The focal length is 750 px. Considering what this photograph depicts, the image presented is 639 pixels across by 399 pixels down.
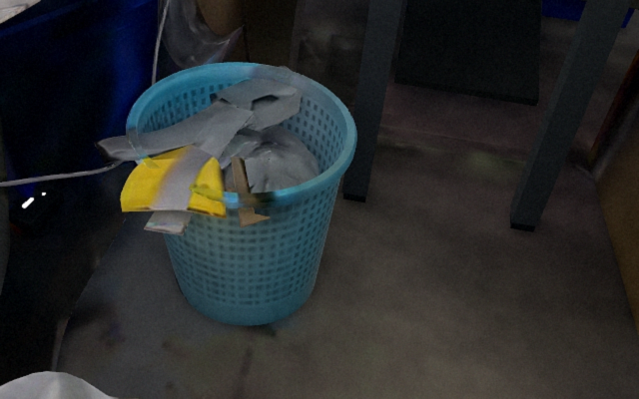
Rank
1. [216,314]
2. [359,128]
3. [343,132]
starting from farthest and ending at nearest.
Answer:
[359,128]
[216,314]
[343,132]

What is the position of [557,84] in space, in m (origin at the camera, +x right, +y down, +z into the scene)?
(0.339, -0.164, 1.062)

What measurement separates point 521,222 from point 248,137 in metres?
0.497

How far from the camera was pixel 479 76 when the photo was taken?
1.454 meters

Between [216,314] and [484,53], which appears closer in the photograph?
[216,314]

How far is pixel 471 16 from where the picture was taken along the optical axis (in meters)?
1.539

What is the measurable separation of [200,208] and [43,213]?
1.026ft

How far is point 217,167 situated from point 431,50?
2.484 ft

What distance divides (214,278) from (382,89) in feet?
1.204

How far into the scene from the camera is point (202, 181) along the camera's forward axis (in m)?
0.835

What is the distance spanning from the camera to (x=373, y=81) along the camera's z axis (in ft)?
3.515

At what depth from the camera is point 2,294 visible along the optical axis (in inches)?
37.23

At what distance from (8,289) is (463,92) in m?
0.896

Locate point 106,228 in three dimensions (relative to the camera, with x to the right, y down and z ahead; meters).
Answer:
(-0.304, 0.042, 1.064)

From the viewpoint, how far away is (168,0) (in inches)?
40.69

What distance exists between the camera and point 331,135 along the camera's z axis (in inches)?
39.03

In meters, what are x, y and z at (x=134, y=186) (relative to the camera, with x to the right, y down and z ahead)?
(-0.202, -0.015, 0.813)

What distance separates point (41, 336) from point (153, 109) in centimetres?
32.5

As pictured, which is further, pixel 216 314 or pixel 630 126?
pixel 630 126

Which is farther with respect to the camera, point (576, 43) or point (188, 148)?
point (576, 43)

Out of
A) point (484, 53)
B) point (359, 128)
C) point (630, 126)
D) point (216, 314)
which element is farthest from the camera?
point (484, 53)

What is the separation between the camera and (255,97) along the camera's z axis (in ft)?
3.270

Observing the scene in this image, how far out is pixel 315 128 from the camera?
1022 mm
